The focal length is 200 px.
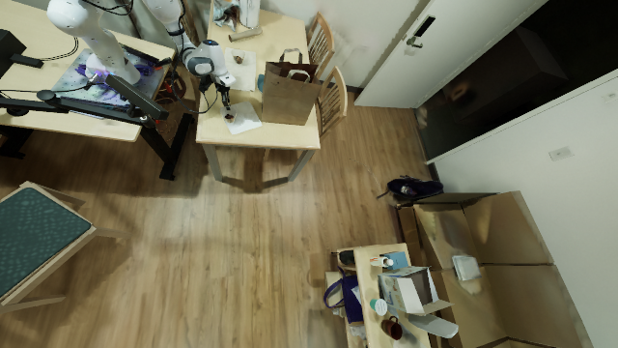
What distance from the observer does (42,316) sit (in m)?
1.228

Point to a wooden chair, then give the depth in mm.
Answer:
[344, 104], 1438 mm

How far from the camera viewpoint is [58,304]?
126.5 centimetres

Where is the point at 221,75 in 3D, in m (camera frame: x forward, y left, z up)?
(0.986, 0.436, 0.489)

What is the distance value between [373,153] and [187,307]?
2365 millimetres

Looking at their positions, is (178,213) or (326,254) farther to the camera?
(326,254)

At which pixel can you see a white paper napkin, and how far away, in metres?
(247,123), 1.257 metres

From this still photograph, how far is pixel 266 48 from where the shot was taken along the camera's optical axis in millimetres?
1538

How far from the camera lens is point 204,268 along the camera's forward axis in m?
1.562

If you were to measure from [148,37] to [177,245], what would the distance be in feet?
6.414

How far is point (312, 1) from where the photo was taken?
1720 millimetres

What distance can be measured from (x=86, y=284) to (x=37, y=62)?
53.33 inches

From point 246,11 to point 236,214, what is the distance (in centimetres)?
159.6

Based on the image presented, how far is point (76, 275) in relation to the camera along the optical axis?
1.334m

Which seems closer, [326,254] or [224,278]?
[224,278]

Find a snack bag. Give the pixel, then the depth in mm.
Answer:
(230,19), 1476 mm

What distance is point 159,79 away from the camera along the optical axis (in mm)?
1157

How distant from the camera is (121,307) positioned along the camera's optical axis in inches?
52.95

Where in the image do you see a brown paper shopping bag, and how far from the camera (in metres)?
(295, 88), 1.079 metres

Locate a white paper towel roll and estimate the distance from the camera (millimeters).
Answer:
(252, 14), 1468 millimeters

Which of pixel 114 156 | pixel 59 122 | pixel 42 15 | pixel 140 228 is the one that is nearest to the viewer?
pixel 59 122

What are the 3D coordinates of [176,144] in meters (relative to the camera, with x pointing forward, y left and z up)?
(1.747, 1.173, 0.260)
